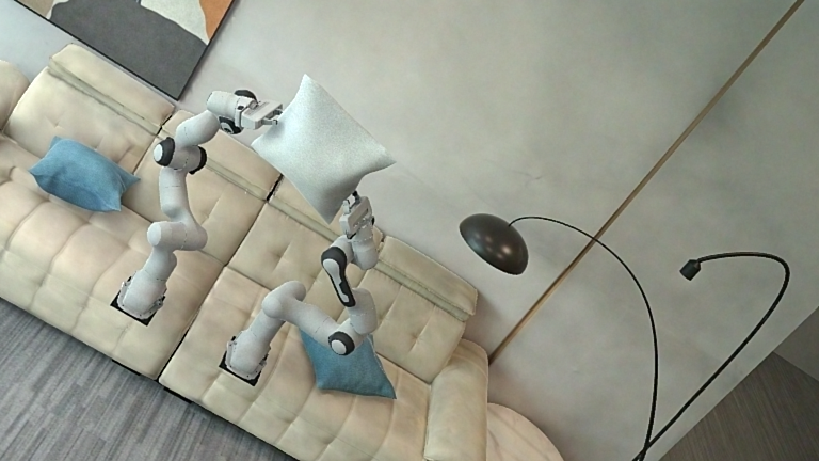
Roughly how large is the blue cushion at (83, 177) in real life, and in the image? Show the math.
Physical span ≈ 37.6 cm
Opposite edges: (45, 156), (120, 199)
Apparent span = √((120 - 45)² + (199 - 156)²) = 86 px
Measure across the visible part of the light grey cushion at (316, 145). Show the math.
Physical span ≈ 37.2 cm
Opposite edges: (283, 112), (357, 186)
Apparent span = √((357 - 283)² + (186 - 112)²) = 105 px
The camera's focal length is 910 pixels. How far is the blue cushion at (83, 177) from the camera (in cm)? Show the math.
Distance = focal length · physical span / apparent span = 910 · 37.6 / 86 = 397.9 cm
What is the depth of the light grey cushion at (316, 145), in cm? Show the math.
Distance = focal length · physical span / apparent span = 910 · 37.2 / 105 = 322.4 cm
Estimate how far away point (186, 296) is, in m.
4.051
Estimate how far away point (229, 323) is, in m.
4.063
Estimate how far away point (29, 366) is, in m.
3.750
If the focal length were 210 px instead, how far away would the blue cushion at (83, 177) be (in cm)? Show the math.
Distance = focal length · physical span / apparent span = 210 · 37.6 / 86 = 91.8 cm
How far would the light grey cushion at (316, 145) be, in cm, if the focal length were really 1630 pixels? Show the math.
Distance = focal length · physical span / apparent span = 1630 · 37.2 / 105 = 577.5 cm
